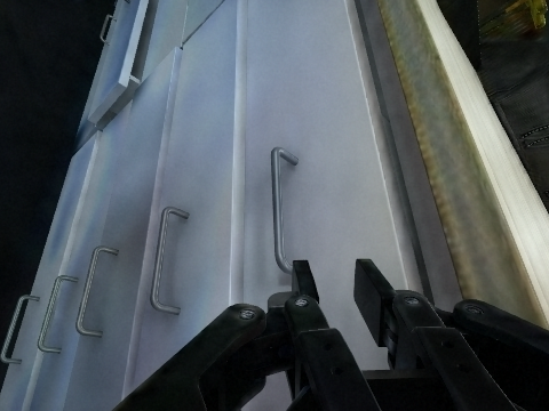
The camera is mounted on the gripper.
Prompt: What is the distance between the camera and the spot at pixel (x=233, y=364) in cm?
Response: 11.6 cm.

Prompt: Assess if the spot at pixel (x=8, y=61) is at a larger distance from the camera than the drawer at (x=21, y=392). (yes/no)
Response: Yes.

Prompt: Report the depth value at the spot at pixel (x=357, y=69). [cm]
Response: 29.2 cm.

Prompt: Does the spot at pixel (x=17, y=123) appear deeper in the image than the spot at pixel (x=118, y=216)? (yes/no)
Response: Yes.

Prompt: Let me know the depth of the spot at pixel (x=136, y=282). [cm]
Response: 39.5 cm.

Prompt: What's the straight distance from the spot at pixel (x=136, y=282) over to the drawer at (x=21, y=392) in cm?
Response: 31.9 cm.

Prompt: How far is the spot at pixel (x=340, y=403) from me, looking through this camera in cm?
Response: 7.3 cm.

